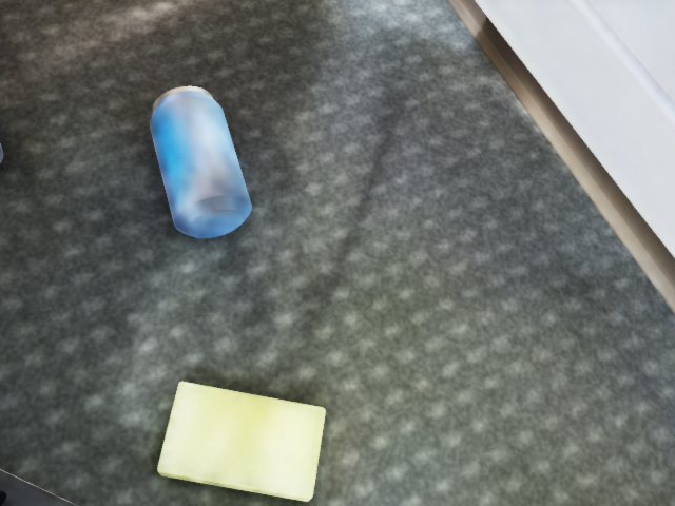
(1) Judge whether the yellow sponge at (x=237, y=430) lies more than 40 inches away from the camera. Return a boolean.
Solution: false
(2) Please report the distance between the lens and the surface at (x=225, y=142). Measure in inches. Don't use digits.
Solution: twenty-two inches
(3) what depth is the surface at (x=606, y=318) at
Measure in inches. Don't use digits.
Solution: twenty-four inches
